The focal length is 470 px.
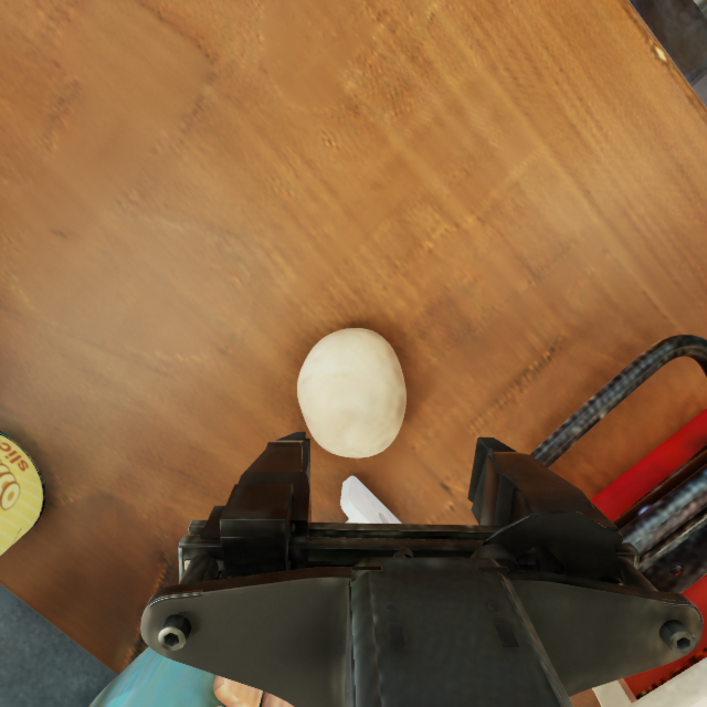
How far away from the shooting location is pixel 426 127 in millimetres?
193

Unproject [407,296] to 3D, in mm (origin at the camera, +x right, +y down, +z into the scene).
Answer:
(24, -25, 208)

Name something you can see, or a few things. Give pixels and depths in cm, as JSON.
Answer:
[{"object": "white potato", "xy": [363, 383], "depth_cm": 18.6}]

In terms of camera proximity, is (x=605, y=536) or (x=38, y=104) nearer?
(x=605, y=536)

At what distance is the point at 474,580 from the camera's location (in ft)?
0.260

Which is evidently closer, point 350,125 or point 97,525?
point 350,125

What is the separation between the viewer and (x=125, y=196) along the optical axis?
199mm

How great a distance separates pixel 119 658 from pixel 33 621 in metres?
0.049

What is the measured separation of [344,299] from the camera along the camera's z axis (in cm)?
20.9

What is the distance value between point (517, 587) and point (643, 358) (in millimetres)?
129

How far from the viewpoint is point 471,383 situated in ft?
0.714

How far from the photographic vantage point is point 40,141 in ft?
0.638

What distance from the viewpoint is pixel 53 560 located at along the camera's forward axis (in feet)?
0.786

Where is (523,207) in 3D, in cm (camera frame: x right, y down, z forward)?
(7.2, -6.2, 20.0)

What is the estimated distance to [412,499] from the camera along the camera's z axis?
0.758ft

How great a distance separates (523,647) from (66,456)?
227 millimetres

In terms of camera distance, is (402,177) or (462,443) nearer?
(402,177)

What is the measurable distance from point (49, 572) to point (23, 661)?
4.1cm
